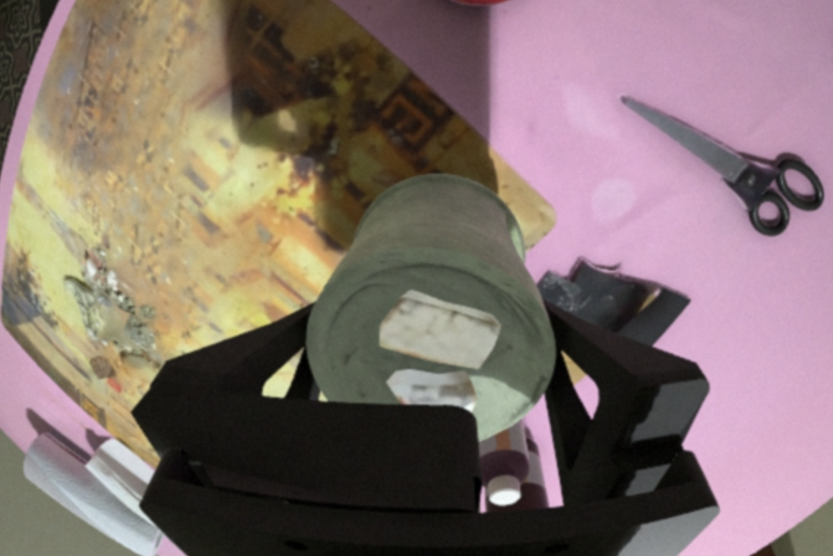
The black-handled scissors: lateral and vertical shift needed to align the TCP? Roughly 19.2 centimetres to the right and 3.9 centimetres up.
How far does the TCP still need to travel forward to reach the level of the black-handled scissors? 7.3 centimetres or so.
